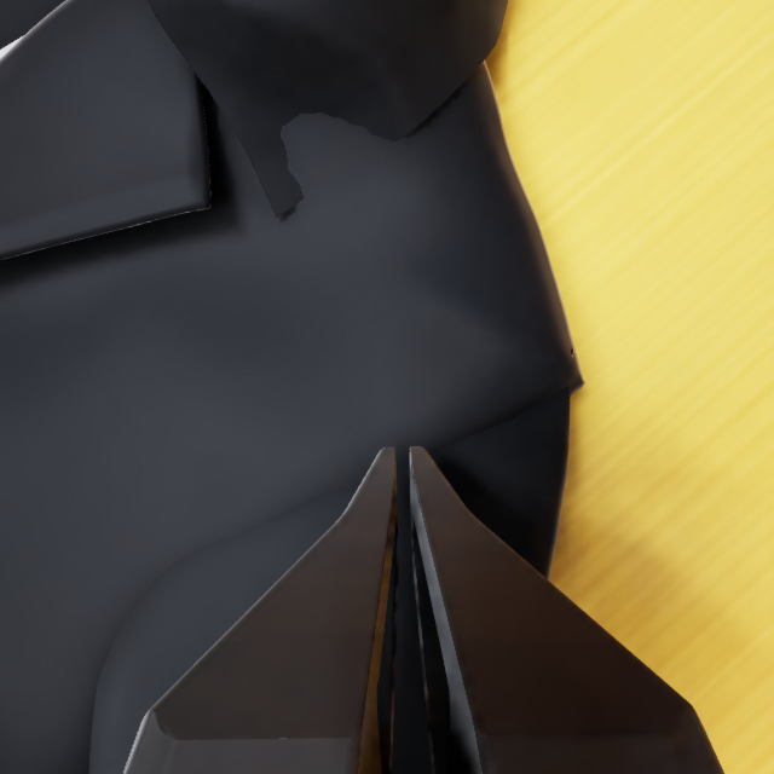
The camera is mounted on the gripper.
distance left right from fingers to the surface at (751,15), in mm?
Right by 112 mm.
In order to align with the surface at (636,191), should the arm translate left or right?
Right.
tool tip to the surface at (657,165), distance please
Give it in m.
0.13 m.
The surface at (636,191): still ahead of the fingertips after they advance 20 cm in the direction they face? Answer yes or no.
No.
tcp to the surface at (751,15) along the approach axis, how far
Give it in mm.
114 mm.
